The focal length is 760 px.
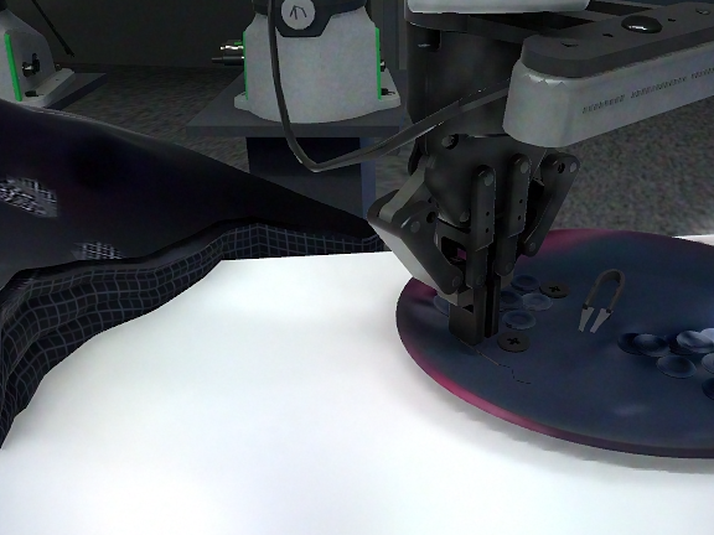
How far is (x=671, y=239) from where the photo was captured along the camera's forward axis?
1.710 feet

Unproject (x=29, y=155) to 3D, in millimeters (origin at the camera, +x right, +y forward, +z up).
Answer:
(-216, 498, 74)

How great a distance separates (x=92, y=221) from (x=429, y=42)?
0.259 metres

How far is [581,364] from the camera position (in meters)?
0.418

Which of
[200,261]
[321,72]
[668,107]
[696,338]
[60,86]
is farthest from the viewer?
[60,86]

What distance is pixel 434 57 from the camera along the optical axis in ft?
1.085

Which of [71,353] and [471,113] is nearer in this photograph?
[471,113]

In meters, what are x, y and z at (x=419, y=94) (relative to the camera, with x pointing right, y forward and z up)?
(0.029, 0.346, 0.079)

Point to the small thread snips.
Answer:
(616, 296)

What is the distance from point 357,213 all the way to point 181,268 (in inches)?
15.63

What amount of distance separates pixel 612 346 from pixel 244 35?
21.57 inches

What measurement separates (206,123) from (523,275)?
43.5cm

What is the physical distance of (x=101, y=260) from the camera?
18.13 inches

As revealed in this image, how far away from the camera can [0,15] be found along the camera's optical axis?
0.863 metres

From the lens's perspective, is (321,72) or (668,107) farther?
(321,72)

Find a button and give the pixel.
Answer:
[713, 367]

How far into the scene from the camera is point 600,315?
0.453 m

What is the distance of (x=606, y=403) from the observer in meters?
0.388

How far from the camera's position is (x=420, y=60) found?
0.338 metres
